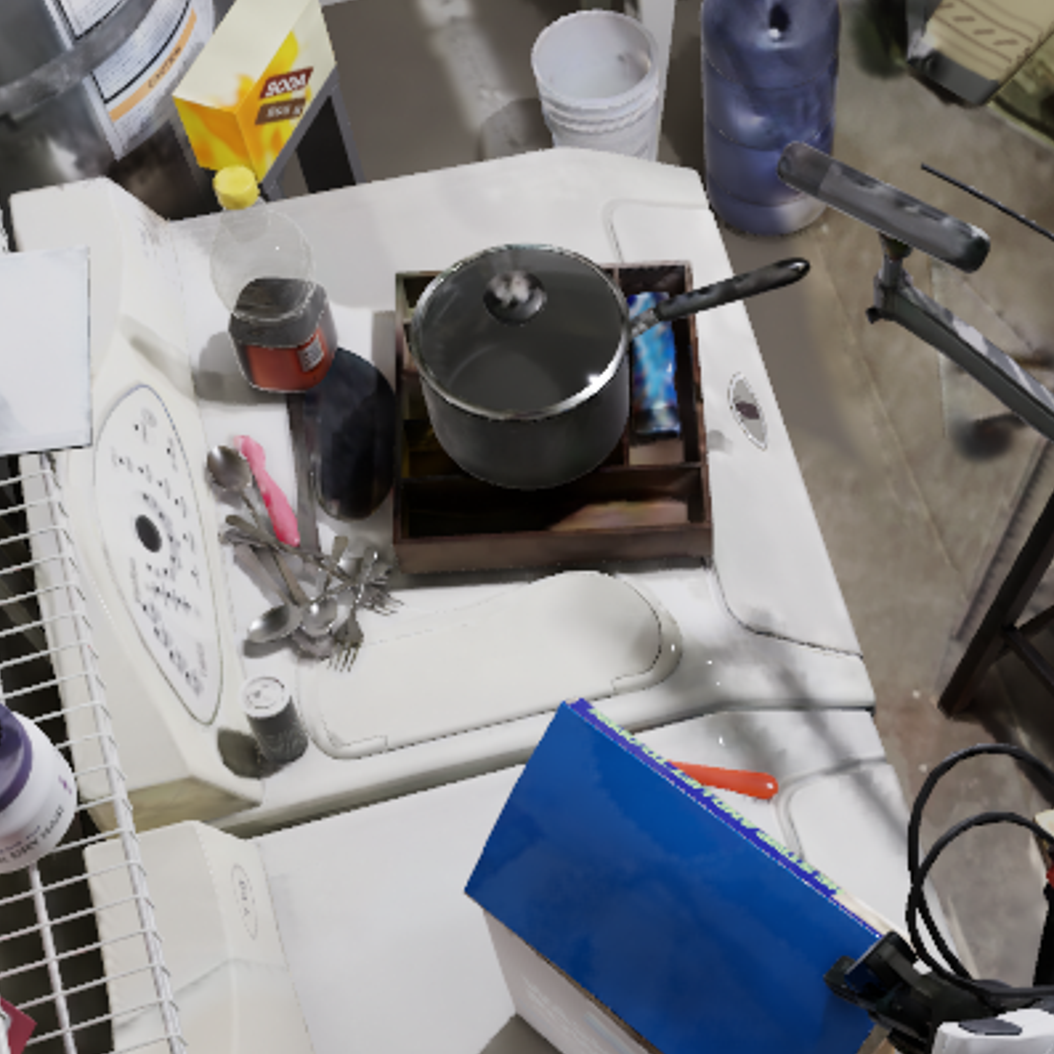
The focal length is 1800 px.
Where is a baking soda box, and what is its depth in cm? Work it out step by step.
Pixel: (253, 59)
Opposite edges: (205, 45), (305, 108)
Span in pixels = sqrt((305 - 205)^2 + (108 - 45)^2) = 118 px
Actual span ≈ 11.8 cm
Depth = focal length * actual span / span in pixels = 1800 * 11.8 / 118 = 180.0 cm
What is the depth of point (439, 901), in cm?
153.3
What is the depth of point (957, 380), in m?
2.88
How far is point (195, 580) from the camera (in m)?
1.61
